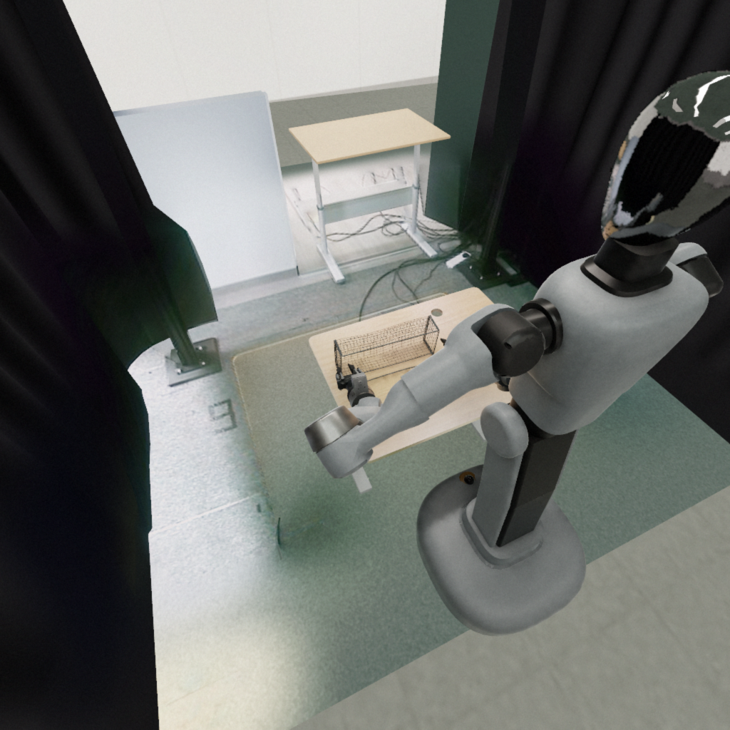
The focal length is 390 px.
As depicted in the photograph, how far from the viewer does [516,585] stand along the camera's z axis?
1.333 m

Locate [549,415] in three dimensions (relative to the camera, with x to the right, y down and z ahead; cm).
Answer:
(40.0, 10.9, 85.4)

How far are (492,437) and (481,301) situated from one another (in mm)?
843

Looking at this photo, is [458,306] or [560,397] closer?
[560,397]

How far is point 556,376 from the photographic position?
0.743 metres

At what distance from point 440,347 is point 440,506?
614 millimetres

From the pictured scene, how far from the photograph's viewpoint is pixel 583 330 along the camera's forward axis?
2.100 feet

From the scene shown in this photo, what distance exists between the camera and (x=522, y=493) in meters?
1.114

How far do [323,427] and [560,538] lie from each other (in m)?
1.207

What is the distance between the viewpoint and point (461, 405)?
1.344m

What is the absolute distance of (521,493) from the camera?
1110mm

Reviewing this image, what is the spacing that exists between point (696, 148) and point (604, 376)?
0.354 meters

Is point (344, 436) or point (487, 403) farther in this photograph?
point (487, 403)

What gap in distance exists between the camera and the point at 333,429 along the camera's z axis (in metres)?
0.676

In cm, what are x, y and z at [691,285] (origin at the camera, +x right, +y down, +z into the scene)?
(54.6, -13.3, 65.6)

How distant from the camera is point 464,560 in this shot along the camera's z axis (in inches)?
54.59

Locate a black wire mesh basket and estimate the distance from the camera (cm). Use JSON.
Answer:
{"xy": [336, 346], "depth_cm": 135.5}

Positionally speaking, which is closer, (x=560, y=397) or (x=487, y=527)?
(x=560, y=397)
